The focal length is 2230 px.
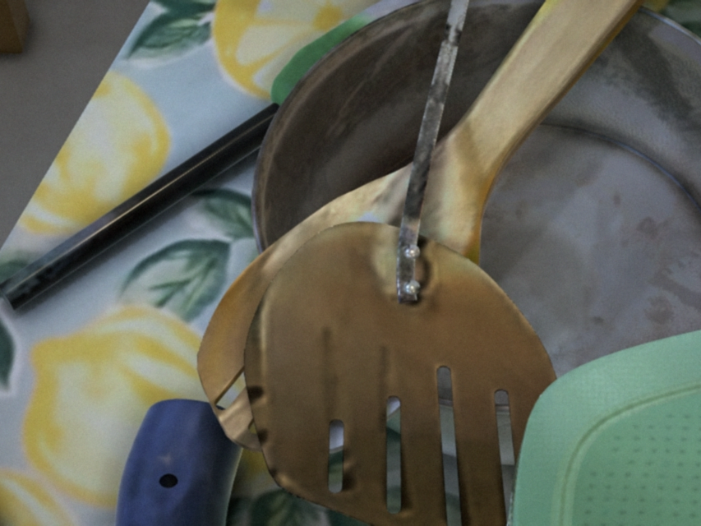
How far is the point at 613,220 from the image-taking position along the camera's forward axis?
0.727 m

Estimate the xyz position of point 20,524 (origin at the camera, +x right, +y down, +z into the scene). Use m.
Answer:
(-0.101, 0.080, 0.685)

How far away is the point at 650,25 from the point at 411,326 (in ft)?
0.455

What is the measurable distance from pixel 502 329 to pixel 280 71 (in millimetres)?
161

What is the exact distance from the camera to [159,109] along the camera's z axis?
30.46 inches

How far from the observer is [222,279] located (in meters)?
0.729

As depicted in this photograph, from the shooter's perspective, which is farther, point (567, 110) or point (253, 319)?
point (567, 110)

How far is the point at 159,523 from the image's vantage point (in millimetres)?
637

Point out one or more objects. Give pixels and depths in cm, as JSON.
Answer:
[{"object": "slotted metal spatula", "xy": [391, 340], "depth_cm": 63.8}]

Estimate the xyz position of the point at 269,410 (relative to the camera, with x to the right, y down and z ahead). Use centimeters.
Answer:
(-2.3, 4.1, 62.7)

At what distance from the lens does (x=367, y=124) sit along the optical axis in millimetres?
734

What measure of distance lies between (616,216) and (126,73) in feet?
0.599

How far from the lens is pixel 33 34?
182.6 centimetres

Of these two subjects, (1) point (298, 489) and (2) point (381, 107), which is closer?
(1) point (298, 489)

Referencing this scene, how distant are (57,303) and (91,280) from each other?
1.4 cm

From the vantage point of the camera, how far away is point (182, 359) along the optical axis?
0.713 meters

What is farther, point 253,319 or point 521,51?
point 521,51

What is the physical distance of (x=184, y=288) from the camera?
72.9 centimetres
